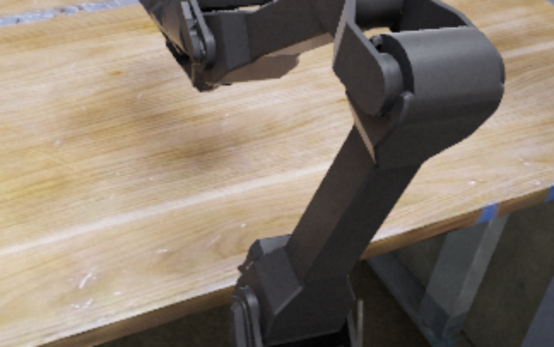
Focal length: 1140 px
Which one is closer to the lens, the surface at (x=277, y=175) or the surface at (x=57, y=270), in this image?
the surface at (x=57, y=270)

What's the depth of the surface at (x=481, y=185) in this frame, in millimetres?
around 1237 mm

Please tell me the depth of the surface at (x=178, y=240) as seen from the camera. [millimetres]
around 1074 mm

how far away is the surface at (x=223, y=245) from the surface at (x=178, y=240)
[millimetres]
around 42 mm

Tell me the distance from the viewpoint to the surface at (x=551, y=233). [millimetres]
around 2039 mm

